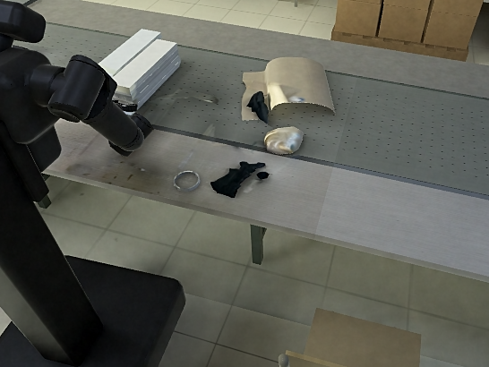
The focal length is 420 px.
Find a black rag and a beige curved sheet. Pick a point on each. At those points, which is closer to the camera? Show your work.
Black rag: at (233, 183), depth ≈ 143.0 cm
Beige curved sheet: at (278, 89), depth ≈ 177.5 cm
Compare the depths: 143.0 < 177.5
Closer to the camera: black rag
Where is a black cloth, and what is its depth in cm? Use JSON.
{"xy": [261, 108], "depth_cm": 171.8}
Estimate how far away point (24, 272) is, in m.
1.152
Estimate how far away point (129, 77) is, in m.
1.695
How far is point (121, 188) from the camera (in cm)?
143.2
